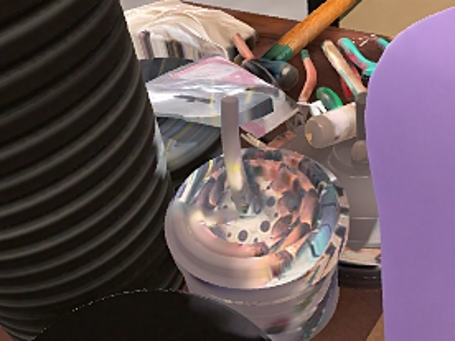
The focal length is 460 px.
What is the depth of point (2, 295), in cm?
32.6
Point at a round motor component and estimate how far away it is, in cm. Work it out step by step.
Pixel: (231, 223)
Endpoints: (187, 177), (341, 253)
Size in the image = √((341 − 187)² + (253 − 177)²) = 172 px
Real size ≈ 12.1 cm
Distance from the camera = focal length × real size / size in the image = 460 × 12.1 / 172 = 32.4 cm
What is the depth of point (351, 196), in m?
0.348
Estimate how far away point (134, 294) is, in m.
0.308
